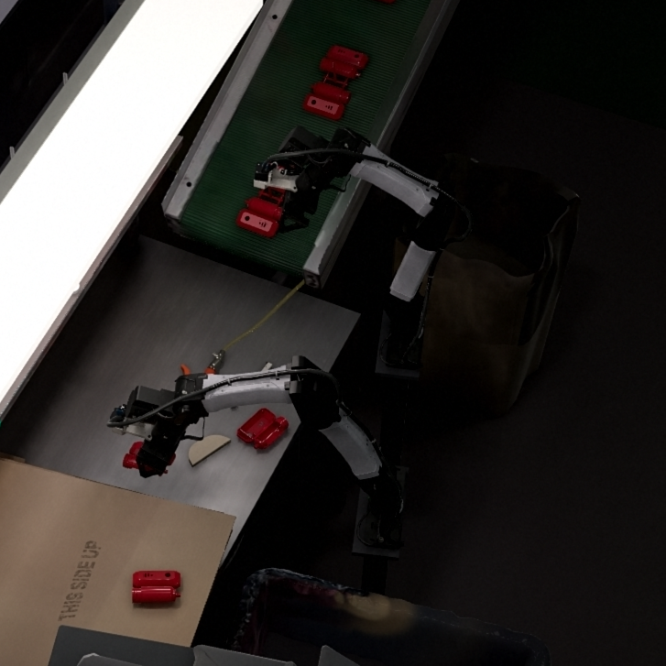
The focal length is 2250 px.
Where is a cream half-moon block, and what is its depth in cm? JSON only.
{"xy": [209, 445], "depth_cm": 472.0}
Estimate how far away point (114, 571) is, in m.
4.336
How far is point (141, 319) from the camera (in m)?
4.950
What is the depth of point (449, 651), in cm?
460.9
